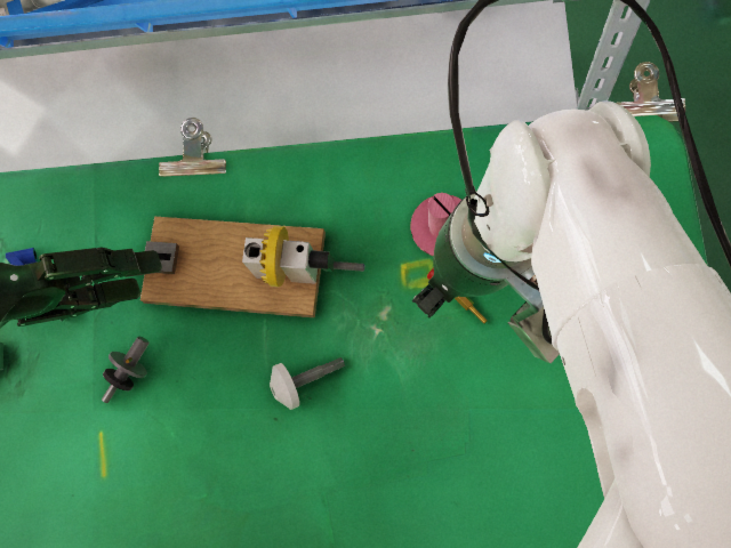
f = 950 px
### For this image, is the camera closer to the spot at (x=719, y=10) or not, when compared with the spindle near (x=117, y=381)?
no

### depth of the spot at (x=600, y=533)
It's roughly 42.4 centimeters from the lens.

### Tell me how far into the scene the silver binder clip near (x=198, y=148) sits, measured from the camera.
Looks like 106.6 centimeters.

